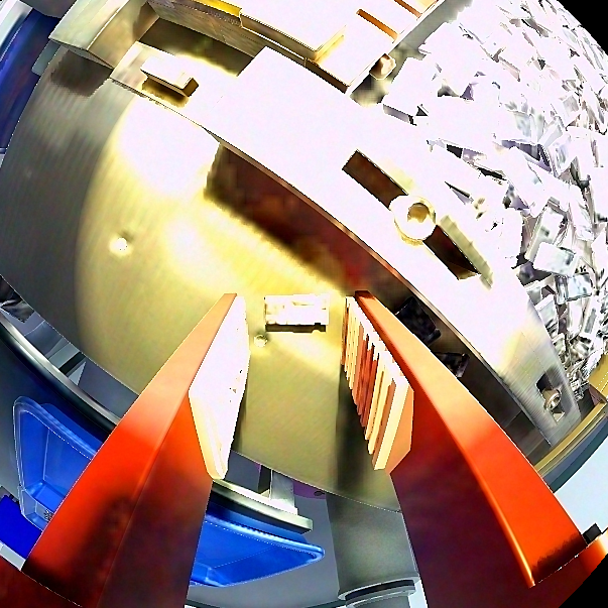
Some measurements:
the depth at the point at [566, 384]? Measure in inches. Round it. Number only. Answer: 3
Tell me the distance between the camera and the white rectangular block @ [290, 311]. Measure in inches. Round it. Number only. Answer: 3
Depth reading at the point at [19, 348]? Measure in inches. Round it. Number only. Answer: 6
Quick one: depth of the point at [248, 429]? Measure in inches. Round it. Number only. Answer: 4
